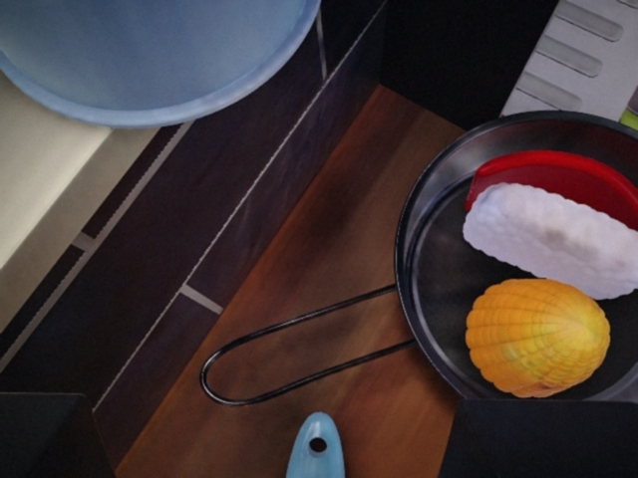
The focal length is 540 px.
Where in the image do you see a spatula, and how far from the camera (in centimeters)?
(324,466), 15.5 centimeters

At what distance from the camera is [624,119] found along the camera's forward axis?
292 millimetres

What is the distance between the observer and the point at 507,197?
0.508ft

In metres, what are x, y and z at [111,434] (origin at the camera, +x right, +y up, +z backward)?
(-0.057, -0.054, -0.149)

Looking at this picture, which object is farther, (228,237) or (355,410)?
(355,410)

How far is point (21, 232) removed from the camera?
72 mm

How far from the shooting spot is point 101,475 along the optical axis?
55 millimetres

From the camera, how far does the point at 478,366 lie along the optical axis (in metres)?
0.169

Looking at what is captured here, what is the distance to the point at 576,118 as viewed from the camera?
16.4cm

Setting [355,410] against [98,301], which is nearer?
[98,301]

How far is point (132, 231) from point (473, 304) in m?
0.117

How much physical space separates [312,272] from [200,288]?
4.6cm

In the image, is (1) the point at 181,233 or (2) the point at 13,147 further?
(1) the point at 181,233

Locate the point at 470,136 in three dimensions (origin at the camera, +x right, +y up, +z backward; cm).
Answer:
(4.6, 3.1, -16.4)

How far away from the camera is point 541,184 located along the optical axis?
6.78 inches

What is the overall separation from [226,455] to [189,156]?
0.106 metres

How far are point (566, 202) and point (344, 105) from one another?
75 millimetres

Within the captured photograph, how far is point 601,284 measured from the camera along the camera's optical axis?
0.155 meters
